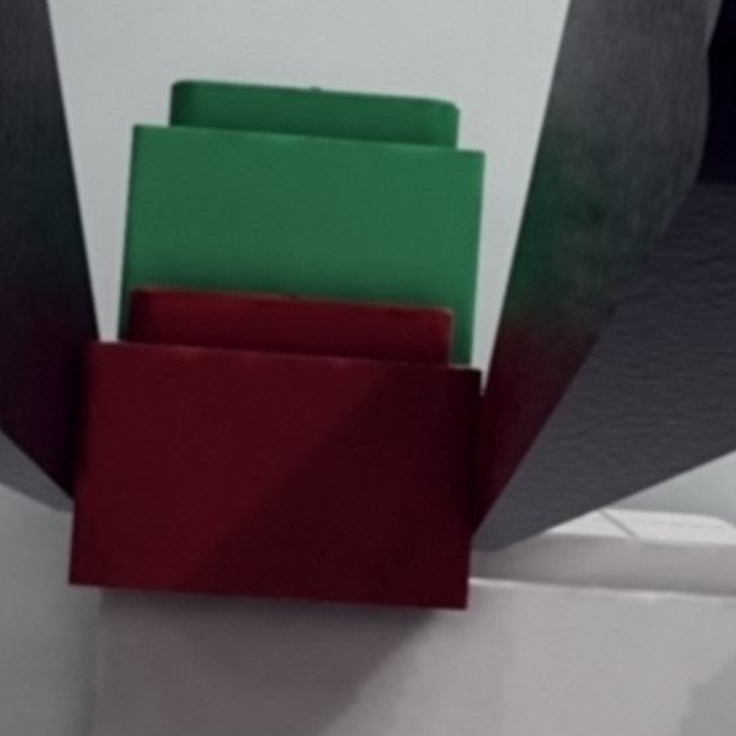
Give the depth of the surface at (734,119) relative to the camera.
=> Approximately 6 cm.
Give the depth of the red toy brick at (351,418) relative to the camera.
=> Approximately 13 cm.
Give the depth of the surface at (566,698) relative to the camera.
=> Approximately 14 cm.
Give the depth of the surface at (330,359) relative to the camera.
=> Approximately 13 cm.
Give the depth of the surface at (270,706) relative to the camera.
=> Approximately 14 cm.
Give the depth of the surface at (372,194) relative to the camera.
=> Approximately 14 cm.
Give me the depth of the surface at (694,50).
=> Approximately 7 cm.
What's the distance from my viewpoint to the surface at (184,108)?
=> Approximately 14 cm.
